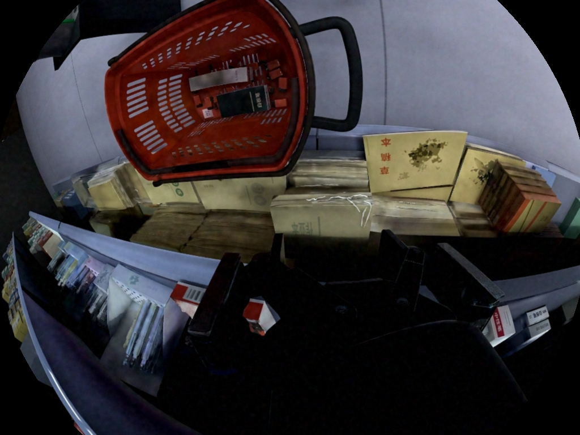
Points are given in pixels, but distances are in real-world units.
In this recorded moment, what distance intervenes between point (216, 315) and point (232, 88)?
2.052ft

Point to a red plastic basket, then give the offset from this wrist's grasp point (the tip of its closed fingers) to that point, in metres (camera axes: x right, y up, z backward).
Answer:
[267,18], offset (-0.068, 0.312, -0.036)

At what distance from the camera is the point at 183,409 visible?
0.325 m

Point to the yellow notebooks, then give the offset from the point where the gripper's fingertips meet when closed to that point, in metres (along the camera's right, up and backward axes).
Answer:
(471,180), offset (0.467, 0.119, -0.241)

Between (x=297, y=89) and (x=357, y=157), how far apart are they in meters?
0.268

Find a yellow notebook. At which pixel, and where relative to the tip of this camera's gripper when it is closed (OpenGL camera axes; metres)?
(393, 171), offset (0.224, 0.132, -0.297)

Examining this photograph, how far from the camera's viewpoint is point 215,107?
563 mm

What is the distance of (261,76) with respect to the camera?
487 mm

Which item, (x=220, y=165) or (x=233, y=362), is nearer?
(x=233, y=362)

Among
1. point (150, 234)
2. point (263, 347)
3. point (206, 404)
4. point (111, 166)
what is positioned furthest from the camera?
point (111, 166)

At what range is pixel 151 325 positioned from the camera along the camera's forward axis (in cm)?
25.4

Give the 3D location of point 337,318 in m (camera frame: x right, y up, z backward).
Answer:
(0.017, -0.035, -0.065)

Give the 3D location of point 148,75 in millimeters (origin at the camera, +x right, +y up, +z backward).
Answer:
(-374, 376, -365)

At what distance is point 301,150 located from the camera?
0.324 m

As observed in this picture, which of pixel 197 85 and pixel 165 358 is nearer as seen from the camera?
pixel 165 358

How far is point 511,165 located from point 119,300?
100.7 cm

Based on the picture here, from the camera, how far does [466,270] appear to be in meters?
0.078

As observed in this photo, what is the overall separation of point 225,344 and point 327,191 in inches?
15.61

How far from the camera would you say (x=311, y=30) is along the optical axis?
0.638ft

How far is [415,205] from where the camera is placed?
0.486m
